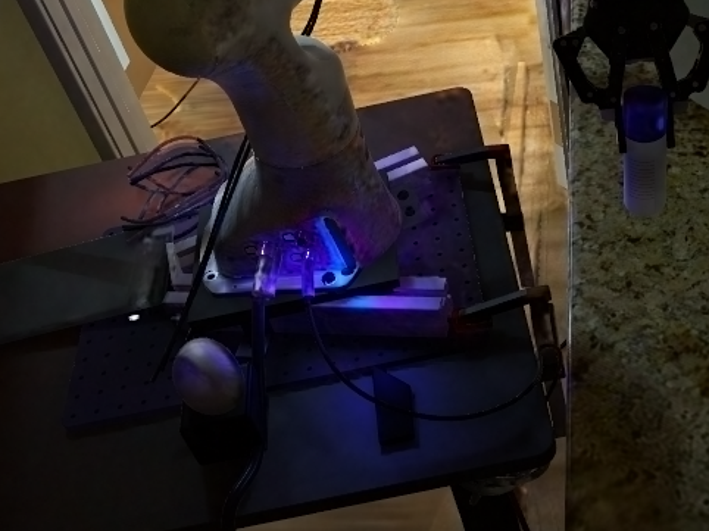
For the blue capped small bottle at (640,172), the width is 3.5 centimeters.
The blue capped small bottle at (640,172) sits 82.2 centimeters from the camera.
